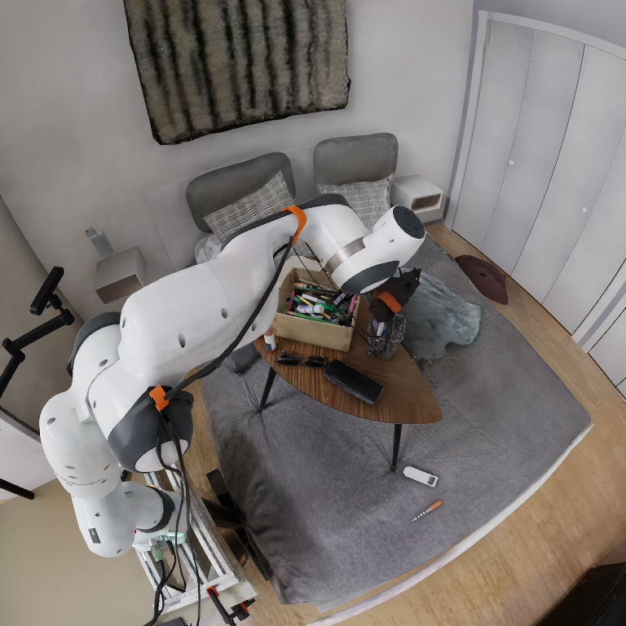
<question>the camera and the black sunglasses at [284, 361] less than 70 inches apart? Return a boolean.</question>
<answer>true</answer>
<question>The black glasses case at [365, 388]: how much farther than point [158, 409]? I need it in inches. Digits only.</question>
<answer>20.1</answer>
<question>Point [412, 567] — depth? I need it in inches. Digits only.</question>
<answer>32.9</answer>
<question>Which one is farther, camera-wise: point [376, 260] or point [237, 434]?</question>
<answer>point [237, 434]</answer>
<question>How far is point [158, 409] located from the black glasses case at [365, 388]? I need it in inches. Digits only.</question>
<answer>23.3</answer>
